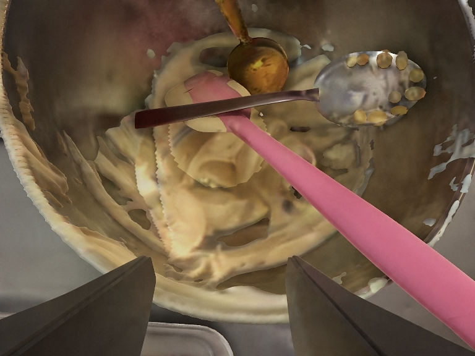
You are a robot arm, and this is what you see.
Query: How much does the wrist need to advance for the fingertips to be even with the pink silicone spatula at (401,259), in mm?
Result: 31 mm.
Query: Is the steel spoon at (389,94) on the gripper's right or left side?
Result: Right.
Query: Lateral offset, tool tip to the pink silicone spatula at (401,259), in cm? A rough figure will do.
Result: Right 7 cm.
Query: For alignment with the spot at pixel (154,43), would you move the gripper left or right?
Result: Left.
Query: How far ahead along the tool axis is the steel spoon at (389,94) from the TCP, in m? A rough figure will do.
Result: 0.13 m.
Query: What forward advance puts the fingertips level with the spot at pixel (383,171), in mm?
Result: 121 mm.
